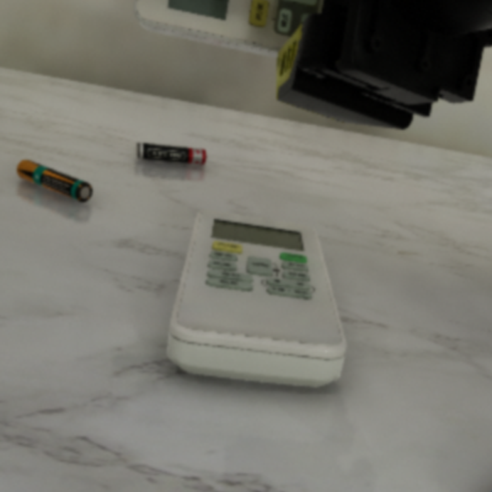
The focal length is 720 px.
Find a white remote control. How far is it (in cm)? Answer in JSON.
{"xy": [246, 256], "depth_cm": 27.6}
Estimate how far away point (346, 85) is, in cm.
28.2
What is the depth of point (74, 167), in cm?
41.0
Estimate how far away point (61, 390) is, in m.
0.199
